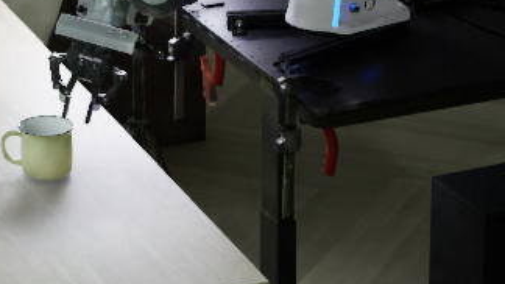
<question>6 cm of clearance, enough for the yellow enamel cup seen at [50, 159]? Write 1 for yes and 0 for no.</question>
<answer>0</answer>
